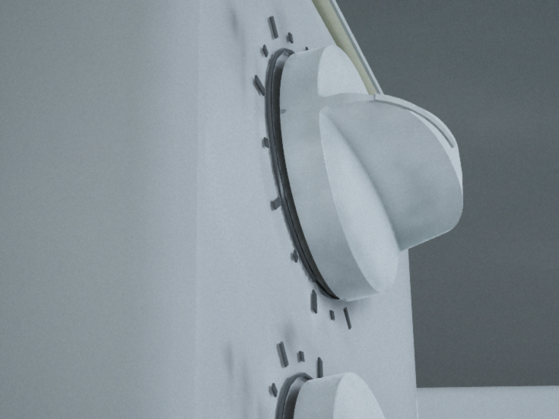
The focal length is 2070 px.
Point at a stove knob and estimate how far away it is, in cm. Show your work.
Position in the image: (394, 179)
Opposite edges: (350, 59), (397, 269)
Size in the image = sqrt((397 - 350)^2 + (269 - 59)^2) = 215 px
True size ≈ 4.3 cm
Depth = focal length * true size / size in the image = 2070 * 4.3 / 215 = 41.4 cm
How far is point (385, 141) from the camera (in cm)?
39.4
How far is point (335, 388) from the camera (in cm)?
36.0
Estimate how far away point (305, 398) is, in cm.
35.9
